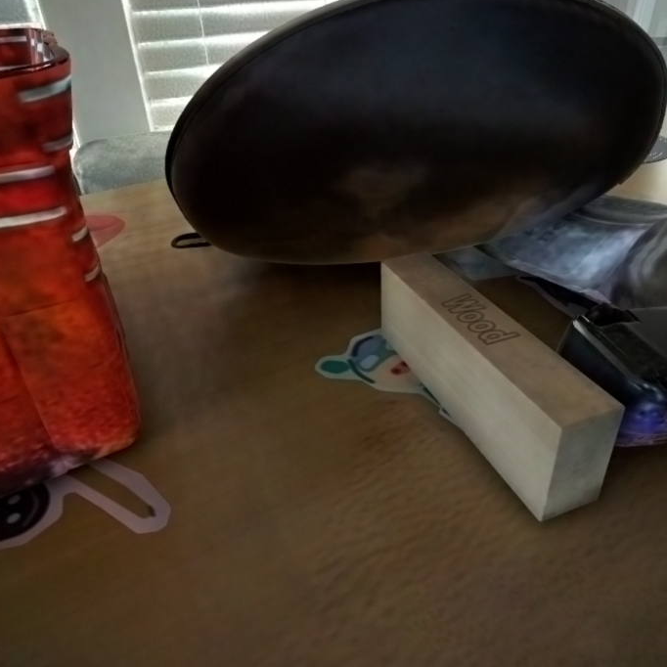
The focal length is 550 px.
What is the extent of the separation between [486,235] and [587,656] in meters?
0.12

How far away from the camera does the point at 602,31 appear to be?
137 millimetres

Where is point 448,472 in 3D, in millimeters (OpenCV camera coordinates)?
(26, 31, 123)

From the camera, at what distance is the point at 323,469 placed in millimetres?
126

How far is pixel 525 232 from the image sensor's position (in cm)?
18.2

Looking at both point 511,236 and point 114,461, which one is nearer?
point 114,461

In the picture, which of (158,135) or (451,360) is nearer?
(451,360)

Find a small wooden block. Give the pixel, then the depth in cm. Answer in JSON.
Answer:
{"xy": [549, 410], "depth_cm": 10.1}

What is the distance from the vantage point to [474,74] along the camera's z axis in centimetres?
13.8

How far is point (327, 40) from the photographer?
0.14 meters

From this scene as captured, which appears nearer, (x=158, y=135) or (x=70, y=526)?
(x=70, y=526)

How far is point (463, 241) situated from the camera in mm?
177

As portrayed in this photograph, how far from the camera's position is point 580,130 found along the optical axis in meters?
0.14

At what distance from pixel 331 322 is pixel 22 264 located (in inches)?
3.82

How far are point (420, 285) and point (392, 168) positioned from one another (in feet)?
0.12

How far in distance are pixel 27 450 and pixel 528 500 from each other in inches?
4.17

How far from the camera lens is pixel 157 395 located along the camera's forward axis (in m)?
0.15

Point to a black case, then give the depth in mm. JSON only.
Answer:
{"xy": [567, 90], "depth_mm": 139}

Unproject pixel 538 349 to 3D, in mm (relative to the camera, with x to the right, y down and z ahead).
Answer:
(44, 3, 116)
